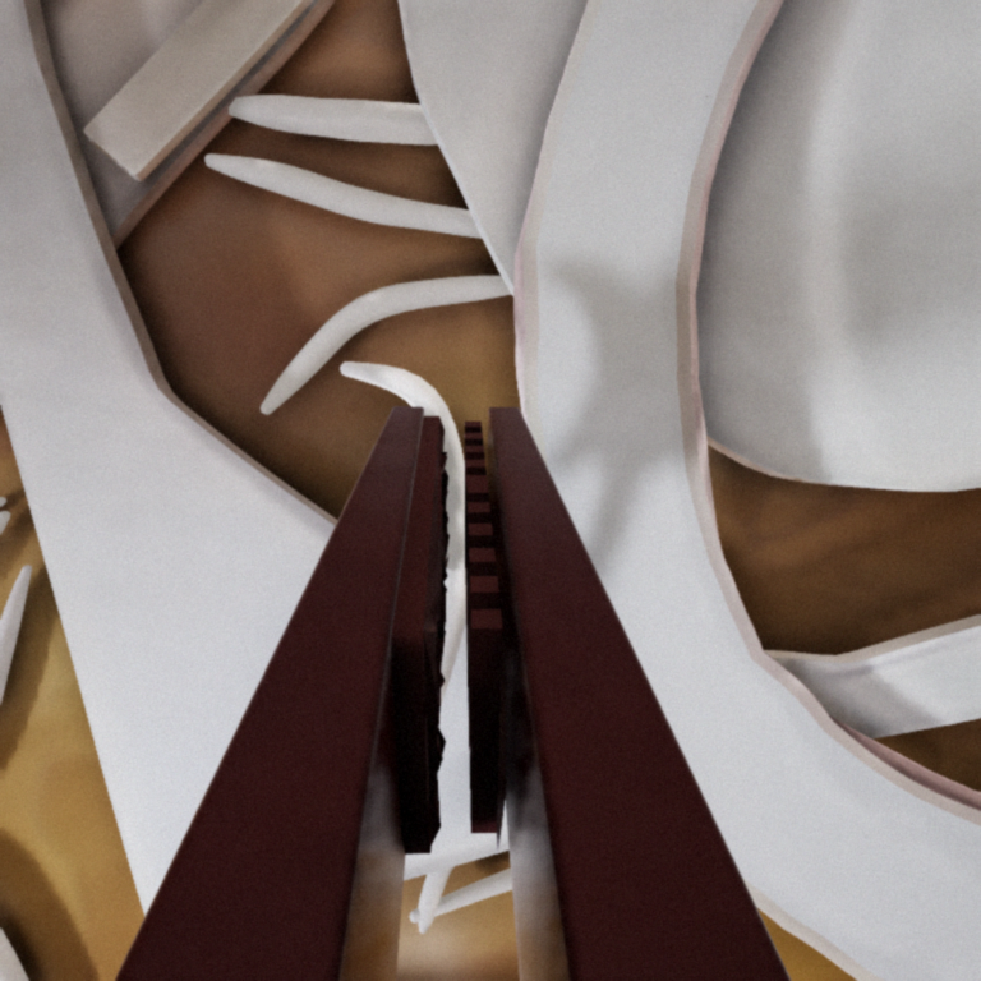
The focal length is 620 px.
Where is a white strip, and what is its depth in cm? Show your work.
Pixel: (334, 118)
Endpoints: (228, 112), (429, 124)
Apparent span = sqrt((429 - 228)**2 + (124 - 112)**2) = 201 px
Actual span ~ 3.6 cm
Depth = focal length * actual span / apparent span = 620 * 3.6 / 201 = 11.1 cm
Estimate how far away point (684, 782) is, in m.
0.028
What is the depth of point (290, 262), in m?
0.115
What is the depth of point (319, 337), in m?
0.111
